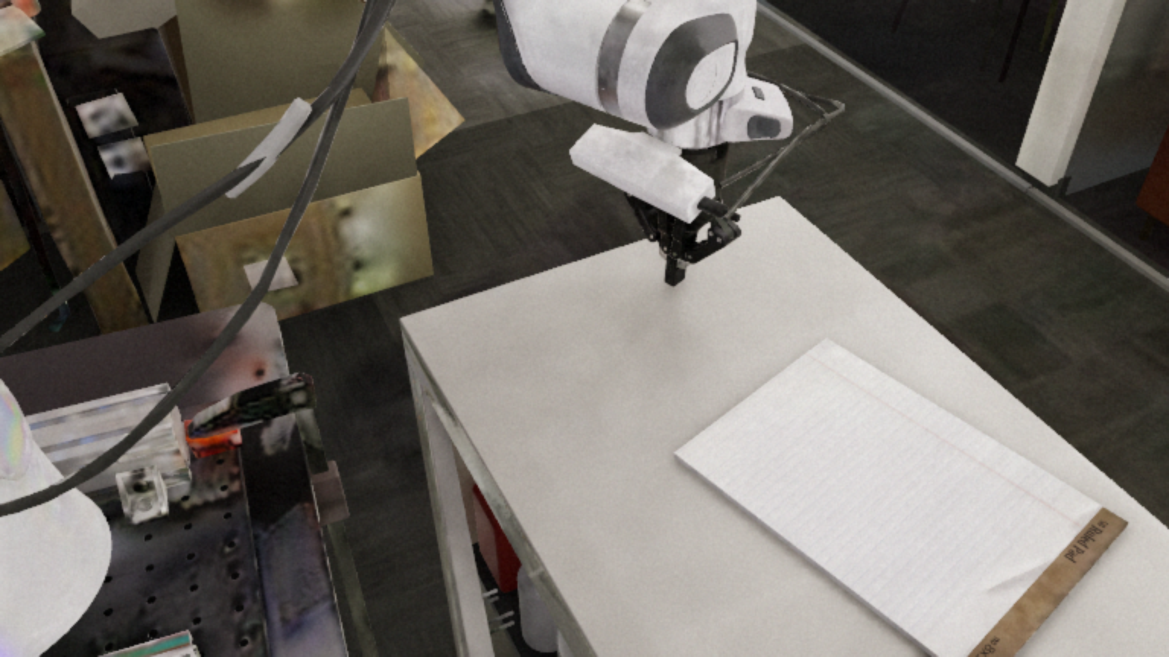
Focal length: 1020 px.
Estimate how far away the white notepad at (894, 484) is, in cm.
82.8
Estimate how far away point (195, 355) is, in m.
0.82
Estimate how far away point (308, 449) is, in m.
0.76
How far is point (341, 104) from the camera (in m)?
0.35
